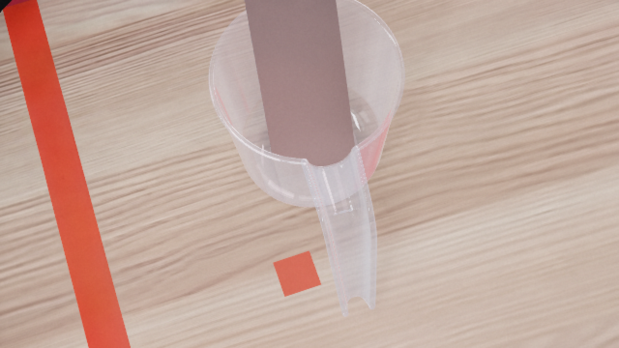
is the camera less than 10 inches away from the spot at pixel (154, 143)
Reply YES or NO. NO
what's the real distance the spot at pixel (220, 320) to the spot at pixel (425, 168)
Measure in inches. ~5.3 inches
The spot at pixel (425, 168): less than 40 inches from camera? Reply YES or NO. YES
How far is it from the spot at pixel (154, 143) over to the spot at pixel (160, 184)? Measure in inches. ~1.0 inches
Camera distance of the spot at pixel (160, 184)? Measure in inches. ~27.8 inches
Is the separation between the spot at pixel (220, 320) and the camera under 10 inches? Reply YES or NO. NO
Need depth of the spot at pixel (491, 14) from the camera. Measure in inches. ~29.2 inches
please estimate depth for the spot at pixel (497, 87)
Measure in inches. ~28.4 inches
